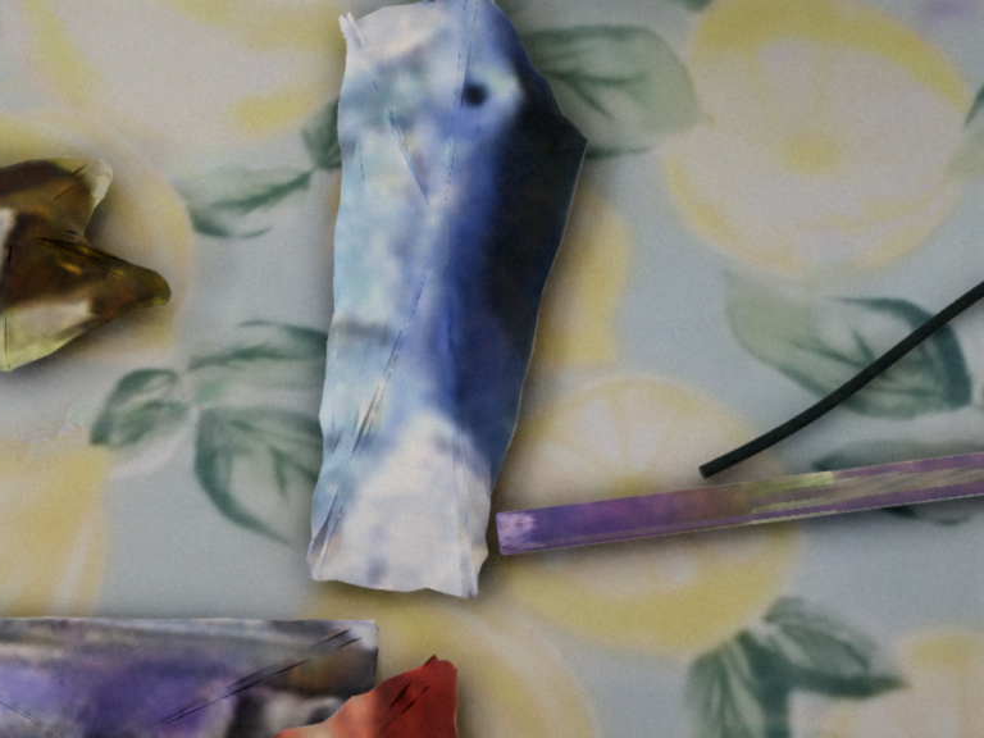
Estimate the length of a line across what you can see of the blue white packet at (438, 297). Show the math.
True size ≈ 4.8 cm
Edges: (334, 291), (539, 303)
Size in the image = √((539 − 334)² + (303 − 291)²) = 205 px
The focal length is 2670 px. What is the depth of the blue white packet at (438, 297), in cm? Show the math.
Depth = focal length × true size / size in the image = 2670 × 4.8 / 205 = 62.5 cm
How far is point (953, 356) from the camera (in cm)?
61.1
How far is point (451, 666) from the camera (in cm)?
57.9
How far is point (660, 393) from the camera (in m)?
0.615
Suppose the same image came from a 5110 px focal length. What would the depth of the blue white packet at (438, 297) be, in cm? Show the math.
Depth = focal length × true size / size in the image = 5110 × 4.8 / 205 = 119.6 cm
